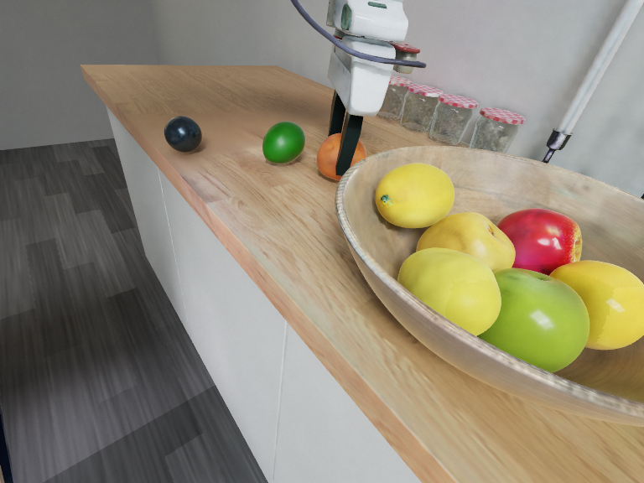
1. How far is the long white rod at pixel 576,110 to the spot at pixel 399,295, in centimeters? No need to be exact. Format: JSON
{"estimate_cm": 61}
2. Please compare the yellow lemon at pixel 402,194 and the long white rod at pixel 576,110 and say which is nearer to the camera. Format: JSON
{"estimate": "yellow lemon"}
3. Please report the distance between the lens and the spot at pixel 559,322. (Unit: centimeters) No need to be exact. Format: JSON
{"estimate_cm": 21}
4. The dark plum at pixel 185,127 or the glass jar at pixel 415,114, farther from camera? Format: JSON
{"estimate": "glass jar"}
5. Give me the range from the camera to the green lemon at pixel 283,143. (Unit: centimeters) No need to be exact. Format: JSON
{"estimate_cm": 52}
